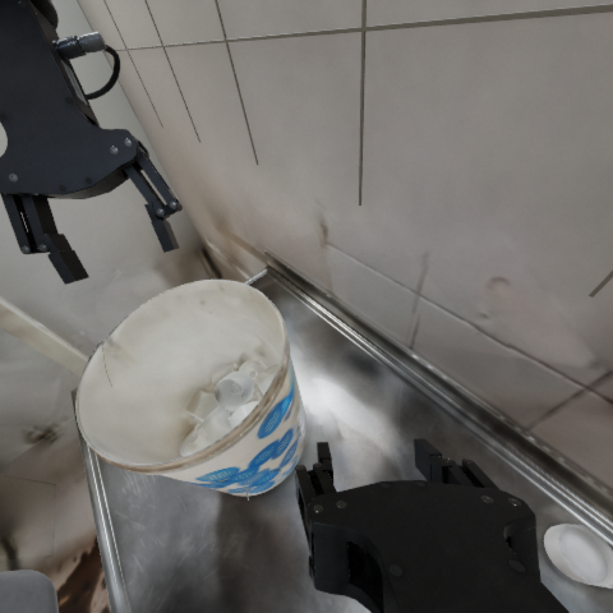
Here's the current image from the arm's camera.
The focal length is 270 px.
Question: Where do I need to move, side to side and up and down, to be pointing at the white cap seen at (x=598, y=570)?
Answer: 29.3 cm to the right; 19.6 cm down.

Question: How much left-right adjustment before the fingers are lined up with the white bucket seen at (x=130, y=390)?
Answer: 26.4 cm to the left.

Question: Determine, in the wrist camera frame, whether the TCP must shift up or down to point straight at point (x=281, y=381).
Answer: Up.

Question: After going 8 cm forward, am I still short of the white bucket seen at (x=130, y=390)?
Answer: Yes.

